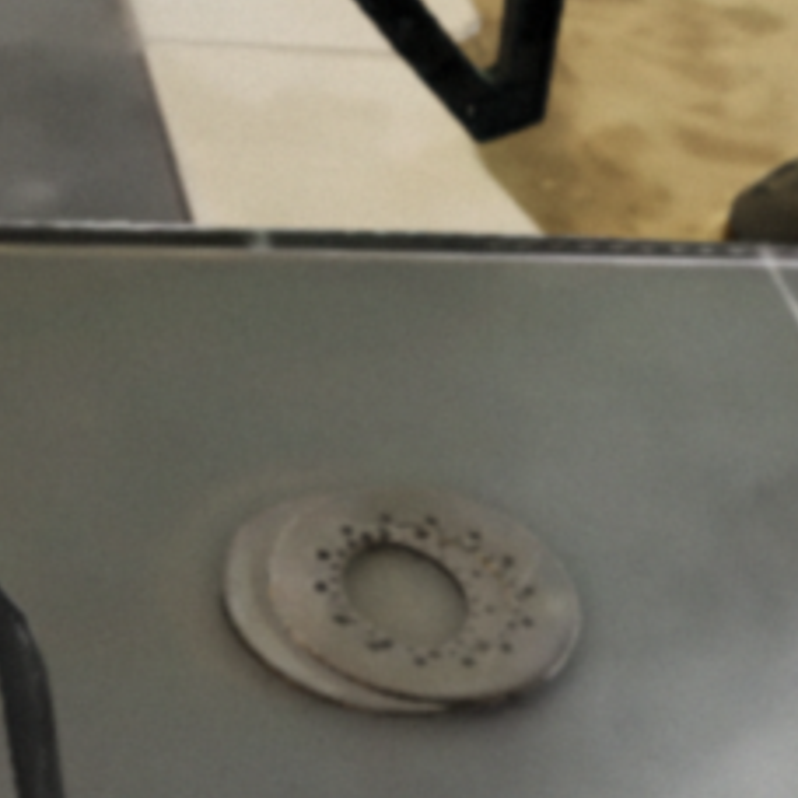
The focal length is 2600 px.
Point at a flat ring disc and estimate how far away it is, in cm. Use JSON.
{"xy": [309, 565], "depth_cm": 78.6}
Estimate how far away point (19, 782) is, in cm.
37.1
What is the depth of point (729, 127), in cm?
141.5
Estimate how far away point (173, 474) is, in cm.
81.5
